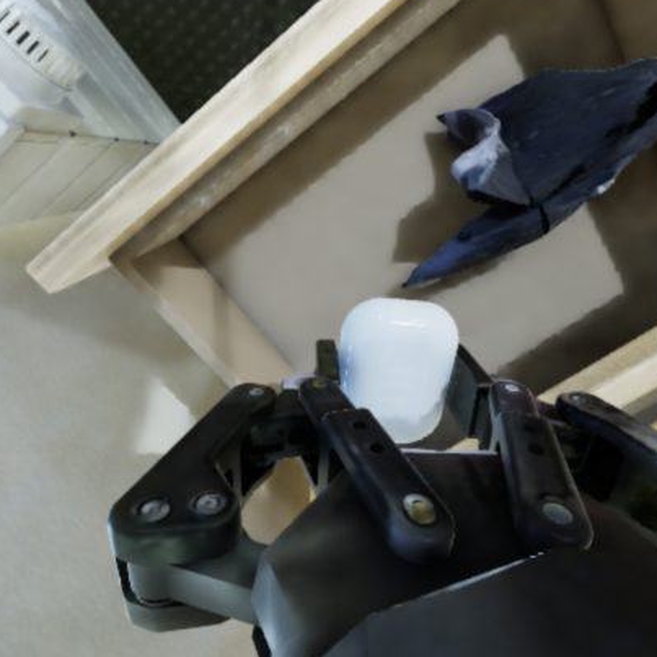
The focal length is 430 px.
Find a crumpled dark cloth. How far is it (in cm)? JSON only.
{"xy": [538, 178], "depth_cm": 25.1}
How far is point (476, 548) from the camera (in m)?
0.08
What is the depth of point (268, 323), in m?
0.34
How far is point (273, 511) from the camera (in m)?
0.48
